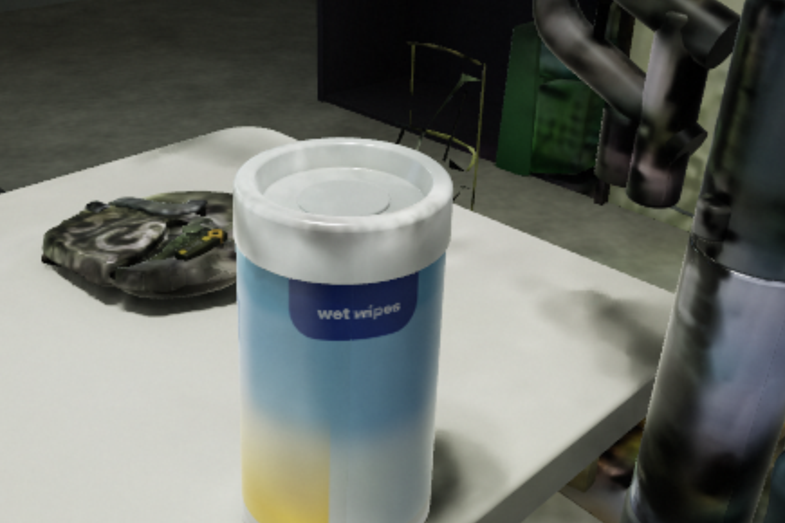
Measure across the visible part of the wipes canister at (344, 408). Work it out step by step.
Real span: about 10.3 cm
Opposite edges: (240, 406), (436, 411)
Span in pixels = sqrt((436 - 240)^2 + (411 - 406)^2) = 196 px
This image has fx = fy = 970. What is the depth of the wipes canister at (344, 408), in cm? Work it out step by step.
Depth = focal length * real span / span in pixels = 970 * 10.3 / 196 = 51.0 cm
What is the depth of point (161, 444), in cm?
61.2
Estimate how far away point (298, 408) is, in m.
0.478
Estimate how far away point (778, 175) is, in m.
0.490
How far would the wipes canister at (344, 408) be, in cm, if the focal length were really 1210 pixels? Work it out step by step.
Depth = focal length * real span / span in pixels = 1210 * 10.3 / 196 = 63.6 cm
